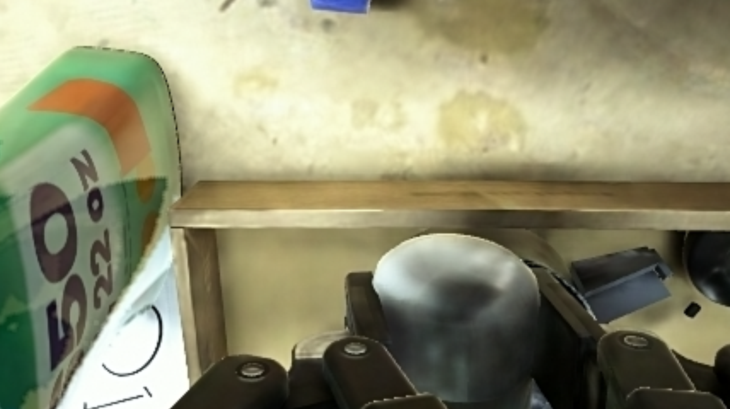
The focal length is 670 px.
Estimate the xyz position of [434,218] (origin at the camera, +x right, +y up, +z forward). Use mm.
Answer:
(23, -5, 226)

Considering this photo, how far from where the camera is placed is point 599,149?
0.846ft

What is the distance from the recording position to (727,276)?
253 millimetres

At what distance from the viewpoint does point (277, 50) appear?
0.811 ft

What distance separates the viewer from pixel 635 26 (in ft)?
0.786

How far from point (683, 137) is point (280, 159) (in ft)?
0.489

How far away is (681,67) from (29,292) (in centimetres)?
22.2

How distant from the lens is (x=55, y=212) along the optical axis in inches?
6.73

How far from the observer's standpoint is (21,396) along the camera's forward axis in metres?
0.163

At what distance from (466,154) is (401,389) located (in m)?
0.164

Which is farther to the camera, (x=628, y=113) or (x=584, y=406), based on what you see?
(x=628, y=113)

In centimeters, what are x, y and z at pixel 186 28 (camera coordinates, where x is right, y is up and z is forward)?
(-6.6, 6.6, 24.5)

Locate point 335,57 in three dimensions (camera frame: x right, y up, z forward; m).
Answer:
(-0.011, 0.055, 0.247)

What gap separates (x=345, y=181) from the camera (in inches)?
10.39

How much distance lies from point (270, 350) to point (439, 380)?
0.167 m

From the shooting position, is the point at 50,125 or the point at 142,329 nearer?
the point at 50,125

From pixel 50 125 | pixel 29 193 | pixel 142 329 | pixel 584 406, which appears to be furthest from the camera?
pixel 142 329

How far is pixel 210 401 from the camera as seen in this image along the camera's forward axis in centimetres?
10.4

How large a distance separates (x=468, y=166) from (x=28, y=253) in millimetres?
162

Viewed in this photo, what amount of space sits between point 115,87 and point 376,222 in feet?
0.327

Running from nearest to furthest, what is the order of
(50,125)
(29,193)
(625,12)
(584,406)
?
(584,406)
(29,193)
(50,125)
(625,12)

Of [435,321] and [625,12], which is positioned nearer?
[435,321]

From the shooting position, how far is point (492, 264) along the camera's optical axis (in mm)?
152
